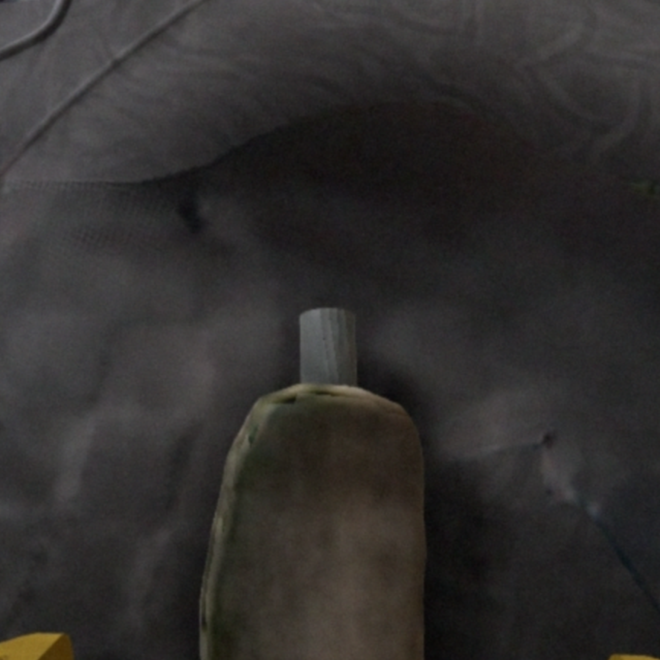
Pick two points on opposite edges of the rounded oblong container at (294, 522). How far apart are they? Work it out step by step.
Real span ≈ 3.6 cm
Edges: (212, 526), (423, 517)
Span in pixels = √((423 - 212)² + (526 - 517)²) = 211 px
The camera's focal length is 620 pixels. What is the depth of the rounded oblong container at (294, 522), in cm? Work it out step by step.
Distance = focal length · real span / span in pixels = 620 · 3.6 / 211 = 10.6 cm
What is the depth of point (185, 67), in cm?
15.4
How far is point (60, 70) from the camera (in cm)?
15.5
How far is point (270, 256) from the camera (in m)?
0.137
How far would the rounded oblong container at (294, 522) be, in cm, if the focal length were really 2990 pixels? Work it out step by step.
Distance = focal length · real span / span in pixels = 2990 · 3.6 / 211 = 51.0 cm
